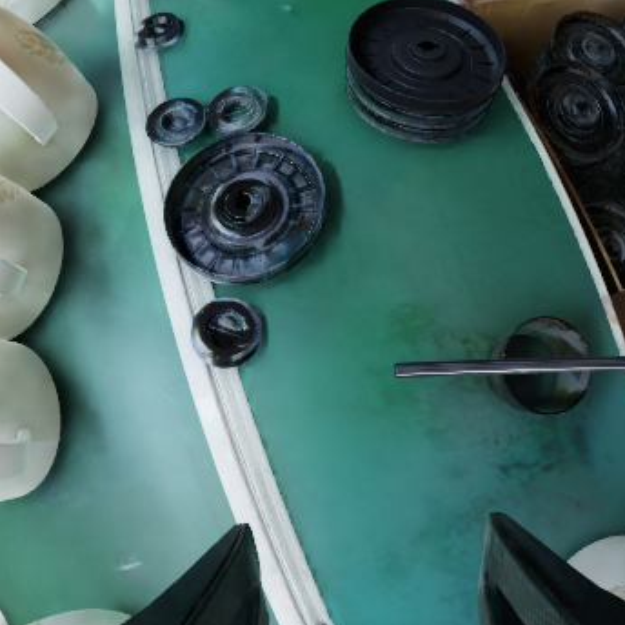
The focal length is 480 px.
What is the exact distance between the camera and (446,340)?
0.378 meters

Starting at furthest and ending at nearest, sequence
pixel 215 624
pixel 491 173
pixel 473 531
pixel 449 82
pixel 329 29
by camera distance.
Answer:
1. pixel 329 29
2. pixel 491 173
3. pixel 449 82
4. pixel 473 531
5. pixel 215 624

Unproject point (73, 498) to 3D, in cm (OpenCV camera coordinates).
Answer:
(-22.7, 15.9, 38.2)

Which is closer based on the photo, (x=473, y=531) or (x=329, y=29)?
(x=473, y=531)

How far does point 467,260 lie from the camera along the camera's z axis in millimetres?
391

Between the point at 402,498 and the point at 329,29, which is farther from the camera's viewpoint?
the point at 329,29

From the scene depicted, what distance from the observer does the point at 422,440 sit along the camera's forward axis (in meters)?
0.362

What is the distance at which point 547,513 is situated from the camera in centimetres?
34.0

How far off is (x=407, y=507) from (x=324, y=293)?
0.188m

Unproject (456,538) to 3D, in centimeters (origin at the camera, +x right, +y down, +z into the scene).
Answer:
(11.6, 18.2, 34.3)

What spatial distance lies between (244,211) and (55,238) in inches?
7.37

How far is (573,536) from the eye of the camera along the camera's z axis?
1.091 feet

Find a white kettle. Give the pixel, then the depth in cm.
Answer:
[6,420], 31.3 cm

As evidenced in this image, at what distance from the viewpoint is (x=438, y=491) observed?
35.3cm

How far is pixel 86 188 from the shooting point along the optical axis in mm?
445

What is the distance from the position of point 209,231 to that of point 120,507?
0.827 feet

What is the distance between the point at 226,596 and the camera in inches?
2.61

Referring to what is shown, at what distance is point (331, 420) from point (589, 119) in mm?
472
